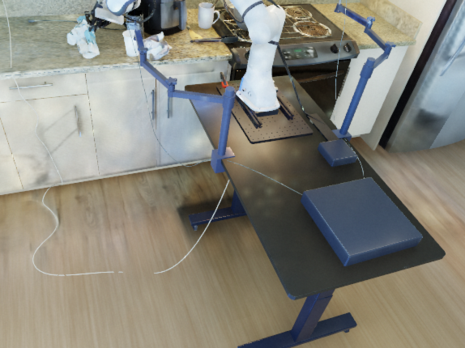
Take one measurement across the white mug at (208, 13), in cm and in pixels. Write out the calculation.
True size ~ 14.3 cm
Edges: (208, 3), (208, 28)
Size in pixels = 28 - 3 = 25 px
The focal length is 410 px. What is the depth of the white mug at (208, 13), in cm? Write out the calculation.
Distance from the camera = focal length * true size / size in pixels = 410 * 14.3 / 25 = 234.5 cm
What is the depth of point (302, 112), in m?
1.933
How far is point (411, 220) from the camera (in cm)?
148.9
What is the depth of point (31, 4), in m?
2.255
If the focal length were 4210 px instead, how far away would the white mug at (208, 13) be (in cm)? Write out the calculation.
Distance from the camera = focal length * true size / size in pixels = 4210 * 14.3 / 25 = 2408.1 cm
